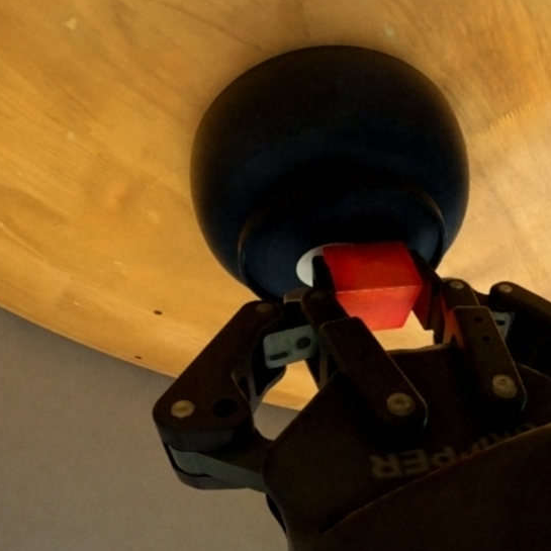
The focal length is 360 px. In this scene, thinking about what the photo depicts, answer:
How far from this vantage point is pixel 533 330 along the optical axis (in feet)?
0.350

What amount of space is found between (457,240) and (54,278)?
0.357 meters

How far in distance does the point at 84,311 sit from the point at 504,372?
1.236 ft

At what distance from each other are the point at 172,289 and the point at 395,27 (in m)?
0.263

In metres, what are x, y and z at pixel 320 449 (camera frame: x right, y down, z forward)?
(0.009, 0.035, 0.068)

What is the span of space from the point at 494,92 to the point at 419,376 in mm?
171

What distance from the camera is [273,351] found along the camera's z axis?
11.7 centimetres

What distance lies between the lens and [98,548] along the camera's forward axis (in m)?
0.317

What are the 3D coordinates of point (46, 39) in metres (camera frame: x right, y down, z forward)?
(-0.121, -0.116, 0.132)

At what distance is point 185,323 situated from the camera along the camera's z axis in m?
0.362

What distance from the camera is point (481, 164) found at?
0.201 meters

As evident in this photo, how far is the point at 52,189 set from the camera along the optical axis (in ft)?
0.703

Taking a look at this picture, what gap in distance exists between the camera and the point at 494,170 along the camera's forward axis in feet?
0.671

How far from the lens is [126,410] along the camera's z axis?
445 mm

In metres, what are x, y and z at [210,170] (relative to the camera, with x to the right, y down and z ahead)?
(-0.030, -0.048, 0.160)

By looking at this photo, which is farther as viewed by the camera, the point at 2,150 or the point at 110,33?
the point at 2,150

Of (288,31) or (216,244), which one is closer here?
(288,31)

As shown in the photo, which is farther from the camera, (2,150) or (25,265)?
(25,265)

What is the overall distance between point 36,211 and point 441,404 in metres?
0.279

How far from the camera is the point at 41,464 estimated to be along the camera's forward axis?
0.326 metres

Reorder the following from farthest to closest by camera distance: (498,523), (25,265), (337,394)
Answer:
(25,265) → (337,394) → (498,523)

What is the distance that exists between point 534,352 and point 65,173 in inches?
10.46

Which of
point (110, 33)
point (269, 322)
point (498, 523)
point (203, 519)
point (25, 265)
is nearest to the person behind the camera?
point (498, 523)
